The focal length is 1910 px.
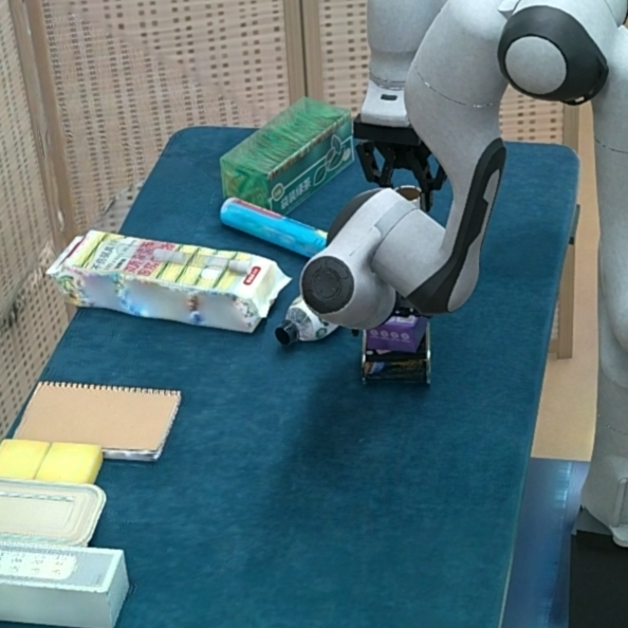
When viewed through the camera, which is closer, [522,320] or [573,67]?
[573,67]

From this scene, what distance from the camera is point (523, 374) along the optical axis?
267.2 cm

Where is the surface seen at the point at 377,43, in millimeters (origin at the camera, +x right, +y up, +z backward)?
(83, 351, -2483)

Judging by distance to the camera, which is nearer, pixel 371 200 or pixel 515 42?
pixel 515 42

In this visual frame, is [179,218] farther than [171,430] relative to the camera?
Yes

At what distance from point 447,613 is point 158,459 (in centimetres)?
49.0

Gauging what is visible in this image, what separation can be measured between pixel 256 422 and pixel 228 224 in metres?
0.516

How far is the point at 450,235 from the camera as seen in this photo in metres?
2.256

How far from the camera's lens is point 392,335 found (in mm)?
2632

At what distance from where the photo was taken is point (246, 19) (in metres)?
3.502

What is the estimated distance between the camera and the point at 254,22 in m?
3.508

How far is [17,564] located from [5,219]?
124.9 cm

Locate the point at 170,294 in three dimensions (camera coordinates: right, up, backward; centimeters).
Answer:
(-21.0, 2.9, -280.4)

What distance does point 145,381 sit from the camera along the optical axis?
2.706 m

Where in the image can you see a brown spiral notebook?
(55, 405)

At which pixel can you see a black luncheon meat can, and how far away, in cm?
(377,362), 264.3 cm

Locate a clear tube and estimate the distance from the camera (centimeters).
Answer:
(180,259), 281.6 centimeters

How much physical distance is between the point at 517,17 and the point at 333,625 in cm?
75.1

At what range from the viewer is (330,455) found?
2542mm

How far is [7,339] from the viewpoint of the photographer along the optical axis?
3492 millimetres
